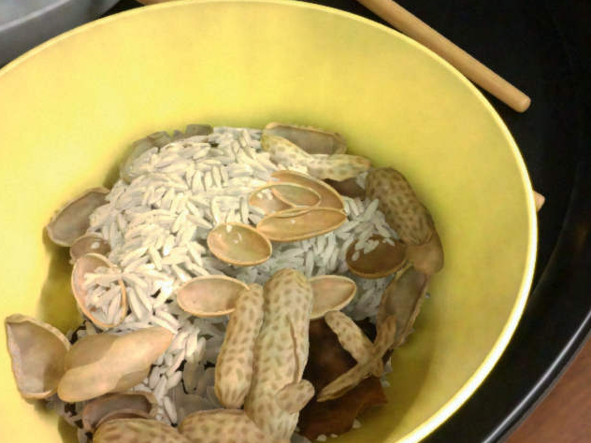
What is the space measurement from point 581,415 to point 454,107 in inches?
2.95

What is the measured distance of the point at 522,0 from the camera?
24.6 cm

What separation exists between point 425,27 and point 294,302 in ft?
0.389

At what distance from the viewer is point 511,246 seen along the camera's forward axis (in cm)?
13.1

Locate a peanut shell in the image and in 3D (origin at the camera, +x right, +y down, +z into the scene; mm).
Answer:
(237,388), at (-11, 33, 139)

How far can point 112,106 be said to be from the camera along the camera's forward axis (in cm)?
17.6

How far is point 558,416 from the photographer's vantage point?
159 millimetres

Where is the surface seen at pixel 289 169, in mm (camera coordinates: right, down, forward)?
(-1, -13, 172)

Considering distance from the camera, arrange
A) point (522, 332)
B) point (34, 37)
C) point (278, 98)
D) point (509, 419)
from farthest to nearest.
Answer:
point (34, 37) → point (278, 98) → point (522, 332) → point (509, 419)

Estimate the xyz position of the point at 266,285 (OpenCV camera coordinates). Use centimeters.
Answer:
(-0.6, 1.4, 15.4)

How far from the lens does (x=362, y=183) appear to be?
0.175 meters

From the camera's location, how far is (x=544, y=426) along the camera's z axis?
0.158 metres

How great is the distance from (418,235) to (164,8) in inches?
3.15

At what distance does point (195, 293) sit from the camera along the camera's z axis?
6.11 inches

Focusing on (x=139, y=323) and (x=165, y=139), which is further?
(x=165, y=139)

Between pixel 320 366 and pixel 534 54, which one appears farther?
pixel 534 54

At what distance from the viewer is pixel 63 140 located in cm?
17.1

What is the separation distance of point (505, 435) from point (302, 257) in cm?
6.2
